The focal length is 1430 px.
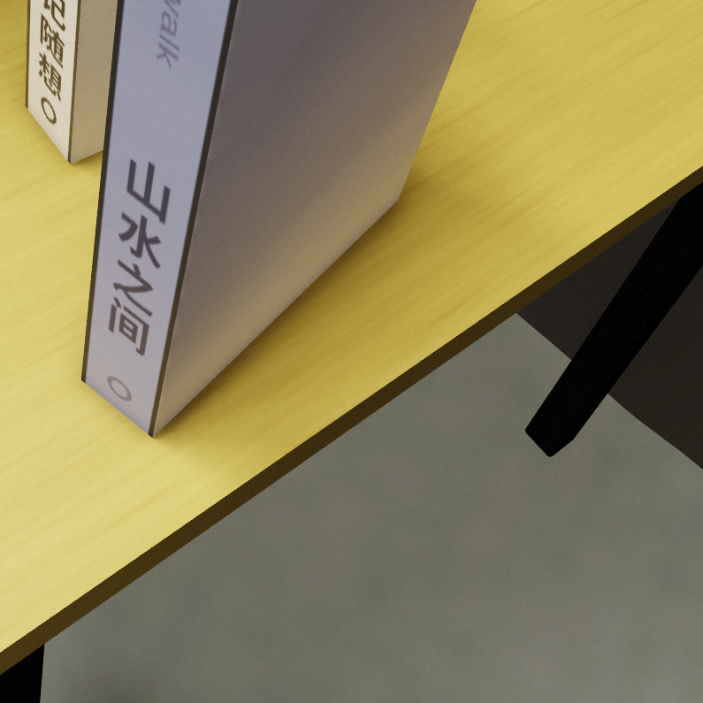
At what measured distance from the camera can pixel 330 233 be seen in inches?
22.48

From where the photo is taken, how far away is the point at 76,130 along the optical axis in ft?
1.930

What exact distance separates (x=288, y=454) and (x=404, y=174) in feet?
0.442

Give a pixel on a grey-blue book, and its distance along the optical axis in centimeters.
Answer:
(286,15), 38.3 centimeters

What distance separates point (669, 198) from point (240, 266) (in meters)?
0.273

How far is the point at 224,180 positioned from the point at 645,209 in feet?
0.984

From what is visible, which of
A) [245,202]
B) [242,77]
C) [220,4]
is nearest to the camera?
[220,4]

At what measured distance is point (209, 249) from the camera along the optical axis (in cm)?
45.7

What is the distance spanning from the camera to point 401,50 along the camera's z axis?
0.490m

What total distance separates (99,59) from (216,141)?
0.587ft

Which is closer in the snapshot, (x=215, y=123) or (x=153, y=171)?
(x=215, y=123)

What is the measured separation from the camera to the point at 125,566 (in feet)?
1.715

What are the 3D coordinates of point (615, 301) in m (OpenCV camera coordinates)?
(0.234, -0.045, 1.259)

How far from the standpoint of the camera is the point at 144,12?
0.377m

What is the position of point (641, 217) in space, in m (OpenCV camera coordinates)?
(0.138, -0.064, 0.675)

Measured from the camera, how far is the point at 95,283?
0.495 meters

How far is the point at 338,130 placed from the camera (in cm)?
48.9

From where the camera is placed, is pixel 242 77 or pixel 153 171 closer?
pixel 242 77
